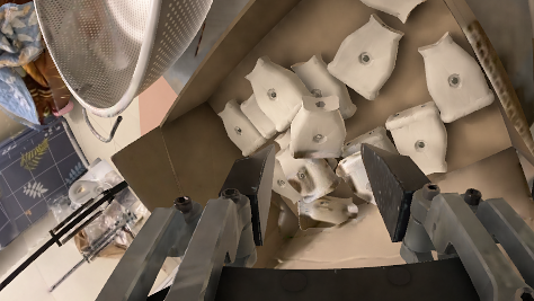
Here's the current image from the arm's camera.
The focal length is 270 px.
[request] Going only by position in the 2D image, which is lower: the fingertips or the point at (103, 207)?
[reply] the point at (103, 207)
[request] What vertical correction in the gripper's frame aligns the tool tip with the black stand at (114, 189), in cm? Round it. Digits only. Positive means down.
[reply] 16
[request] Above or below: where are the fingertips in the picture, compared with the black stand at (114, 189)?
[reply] above
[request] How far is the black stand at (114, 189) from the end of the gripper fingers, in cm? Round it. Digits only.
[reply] 40
